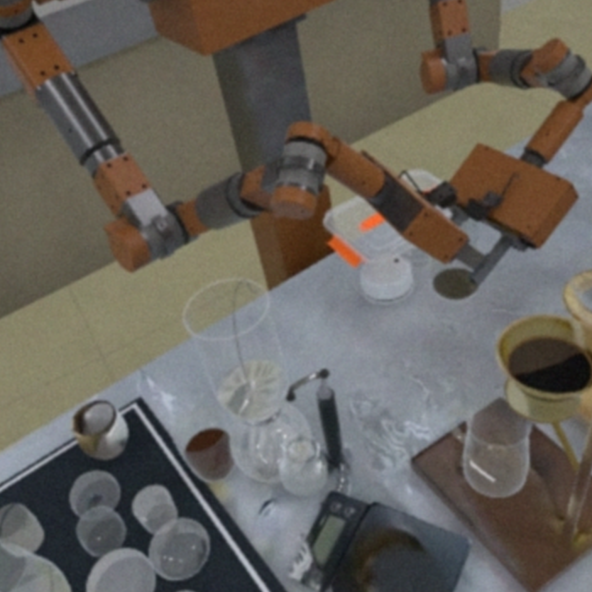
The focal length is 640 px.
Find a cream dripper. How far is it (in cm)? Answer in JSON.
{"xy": [531, 408], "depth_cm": 71.2}
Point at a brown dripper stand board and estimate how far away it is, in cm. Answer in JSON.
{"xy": [533, 528], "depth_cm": 75.3}
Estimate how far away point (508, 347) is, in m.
0.709
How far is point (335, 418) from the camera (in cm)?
81.2
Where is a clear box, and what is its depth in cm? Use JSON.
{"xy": [410, 266], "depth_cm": 103.4}
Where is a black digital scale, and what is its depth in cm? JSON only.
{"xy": [364, 574], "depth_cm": 74.1}
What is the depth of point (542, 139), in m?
0.871
